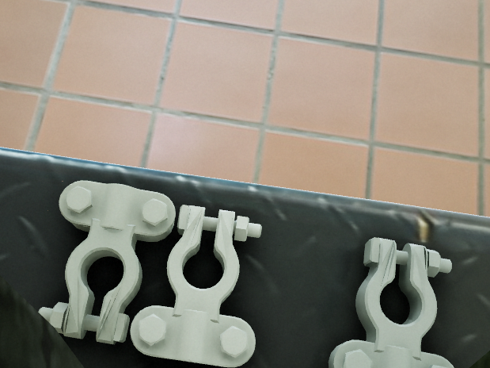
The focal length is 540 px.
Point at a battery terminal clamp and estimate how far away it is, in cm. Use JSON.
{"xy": [104, 218], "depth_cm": 21.6}
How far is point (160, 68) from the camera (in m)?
1.38
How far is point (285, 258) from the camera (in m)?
0.23
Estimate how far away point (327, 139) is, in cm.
133.1
